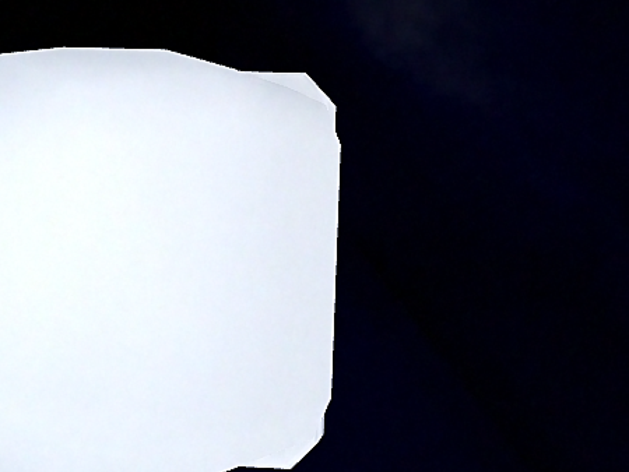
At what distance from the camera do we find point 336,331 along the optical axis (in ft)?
1.177

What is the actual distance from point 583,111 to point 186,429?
0.284 ft

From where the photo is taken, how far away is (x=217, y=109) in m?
0.181

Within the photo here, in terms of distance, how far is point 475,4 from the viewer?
8.33 inches

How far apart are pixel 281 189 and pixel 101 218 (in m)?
0.060

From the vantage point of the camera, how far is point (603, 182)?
0.224 metres

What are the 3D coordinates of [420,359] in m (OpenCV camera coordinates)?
(0.031, 0.036, 0.370)

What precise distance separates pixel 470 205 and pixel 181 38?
9.7 centimetres

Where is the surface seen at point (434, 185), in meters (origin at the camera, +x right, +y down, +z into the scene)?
(0.027, -0.011, 0.281)

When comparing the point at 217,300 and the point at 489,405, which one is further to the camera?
the point at 489,405

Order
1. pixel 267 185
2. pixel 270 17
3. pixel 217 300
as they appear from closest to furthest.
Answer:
pixel 217 300 → pixel 267 185 → pixel 270 17

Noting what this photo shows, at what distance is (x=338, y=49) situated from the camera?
266 millimetres

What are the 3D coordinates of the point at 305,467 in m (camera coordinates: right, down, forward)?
(-0.002, 0.065, 0.360)

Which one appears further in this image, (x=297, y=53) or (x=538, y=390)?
(x=538, y=390)

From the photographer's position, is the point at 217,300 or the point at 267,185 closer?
the point at 217,300

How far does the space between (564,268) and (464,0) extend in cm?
7.3

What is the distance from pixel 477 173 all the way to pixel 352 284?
0.344ft

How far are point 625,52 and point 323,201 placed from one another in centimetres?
7.0

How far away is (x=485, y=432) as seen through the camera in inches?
14.97

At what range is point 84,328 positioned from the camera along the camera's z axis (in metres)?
0.154

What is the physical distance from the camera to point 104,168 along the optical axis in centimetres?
15.6

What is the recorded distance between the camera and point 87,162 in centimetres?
15.3

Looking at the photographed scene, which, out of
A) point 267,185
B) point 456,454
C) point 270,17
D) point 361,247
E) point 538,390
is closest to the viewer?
point 267,185
